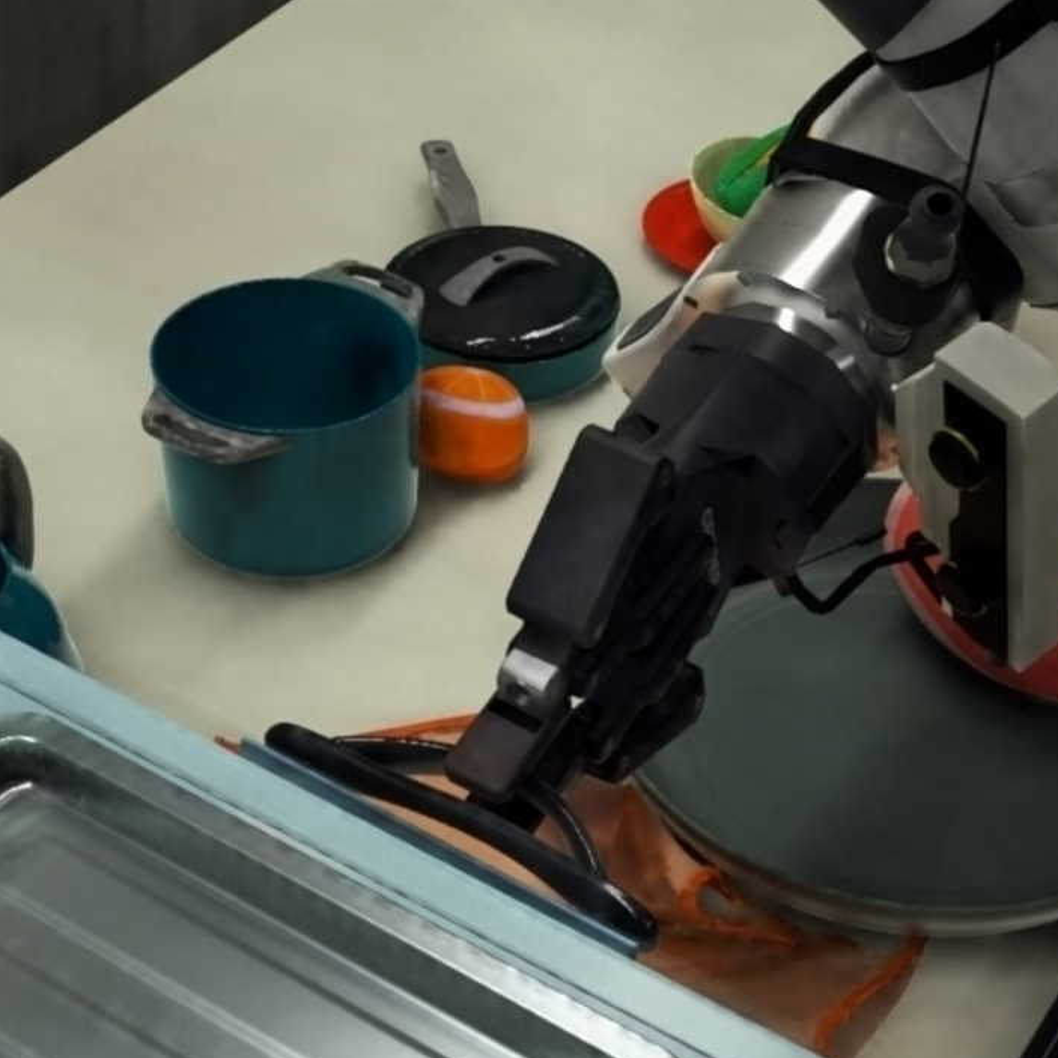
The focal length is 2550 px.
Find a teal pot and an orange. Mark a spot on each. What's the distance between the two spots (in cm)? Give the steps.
Teal pot: pixel (261, 419), depth ≈ 114.7 cm
Orange: pixel (470, 422), depth ≈ 110.6 cm
Difference across the image ≈ 9.6 cm
Depth difference = 114.7 - 110.6 = 4.1 cm
Total distance = √(difference across the image² + depth difference²) = √(9.6² + 4.1²) = 10.4 cm
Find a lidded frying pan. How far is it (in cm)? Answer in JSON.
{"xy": [476, 294], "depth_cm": 117.9}
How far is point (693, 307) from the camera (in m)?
0.82
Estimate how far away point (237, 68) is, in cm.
141.3
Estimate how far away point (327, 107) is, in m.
1.38
